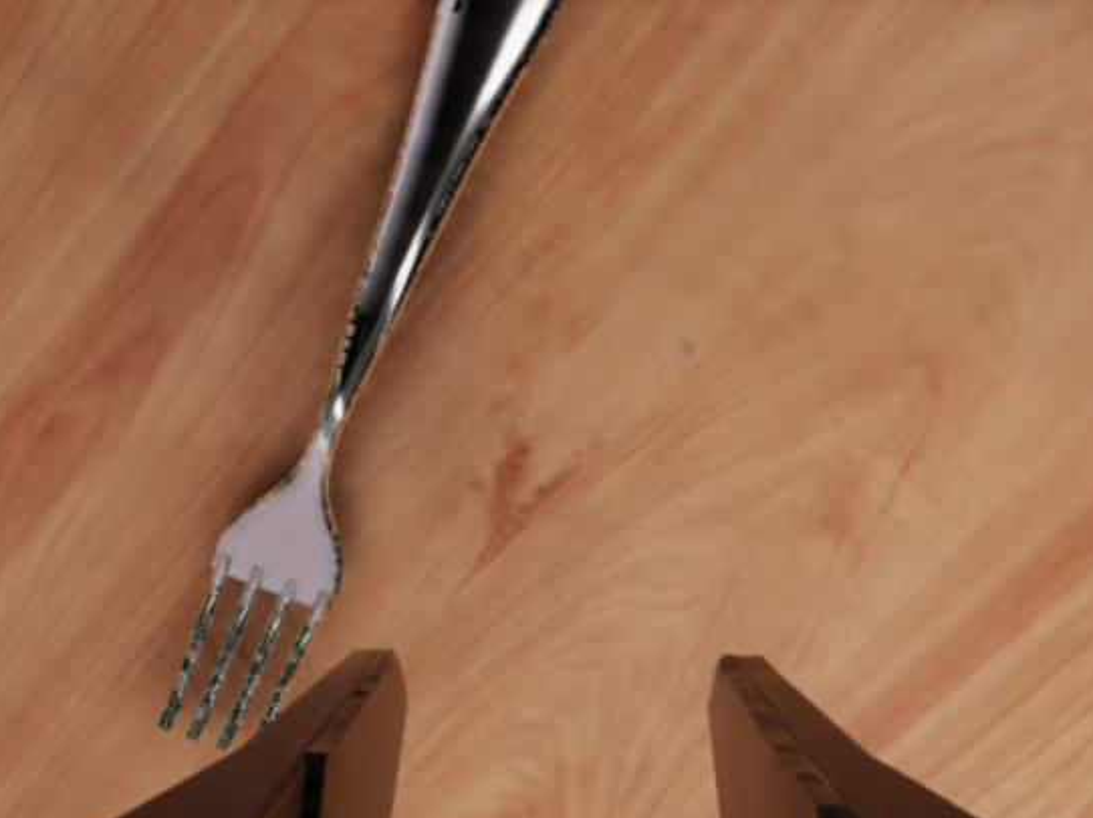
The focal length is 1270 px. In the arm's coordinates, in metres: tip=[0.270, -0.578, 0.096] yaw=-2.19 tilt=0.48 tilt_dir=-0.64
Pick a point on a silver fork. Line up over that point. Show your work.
Silver fork: at (464, 59)
Spot straight below the gripper: (561, 448)
Gap right in the picture ≈ -0.014 m
Gap up in the picture ≈ 0.059 m
Picture right, in the arm's axes = (cos(yaw), sin(yaw)) = (cos(-2.19), sin(-2.19)) = (-0.580, -0.814)
Picture up, in the arm's axes = (-sin(yaw), cos(yaw)) = (0.814, -0.580)
Move = gap right · picture right + gap up · picture up = -0.014 · (-0.580, -0.814) + 0.059 · (0.814, -0.580) = (0.056, -0.023) m
Target = tip + move = (0.270, -0.578) + (0.056, -0.023) = (0.326, -0.601) m
Distance to move = √(0.056² + (-0.023)²) = 0.061 m
Lined up already (within 0.02 m)? 0.061 ≥ 0.02, so no
